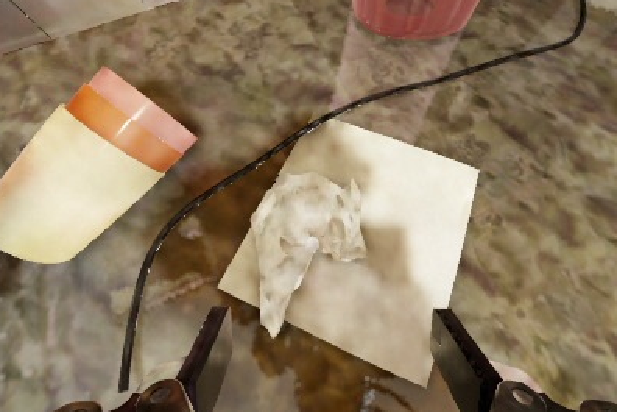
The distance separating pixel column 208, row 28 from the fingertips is 29.3 cm.
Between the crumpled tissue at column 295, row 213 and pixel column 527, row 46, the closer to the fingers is the crumpled tissue at column 295, row 213.
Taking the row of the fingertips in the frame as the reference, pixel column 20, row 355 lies below it.
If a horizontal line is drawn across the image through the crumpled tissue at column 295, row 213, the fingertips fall below it.
